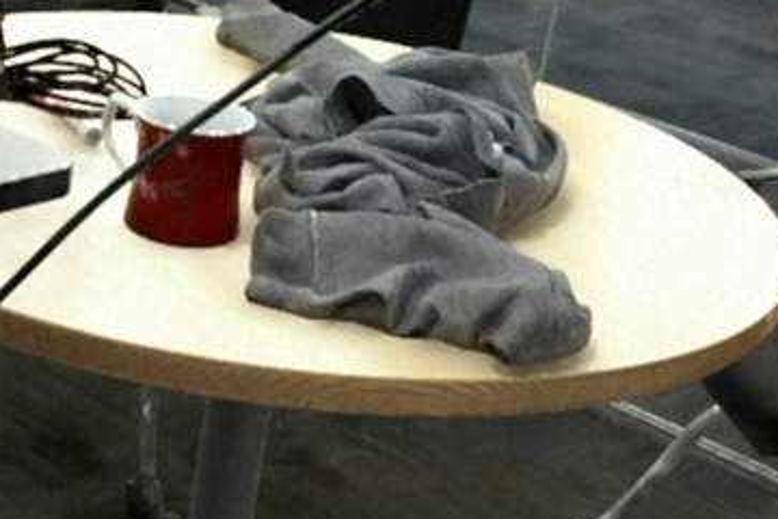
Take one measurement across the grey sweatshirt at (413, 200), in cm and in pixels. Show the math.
Actual size ≈ 26.4 cm
Edge pixels: (253, 207), (557, 194)
Size in pixels = sqrt((557 - 253)^2 + (207 - 194)^2) = 304 px
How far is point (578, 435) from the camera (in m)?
2.680
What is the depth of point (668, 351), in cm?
112.7
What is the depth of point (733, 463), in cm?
263.0
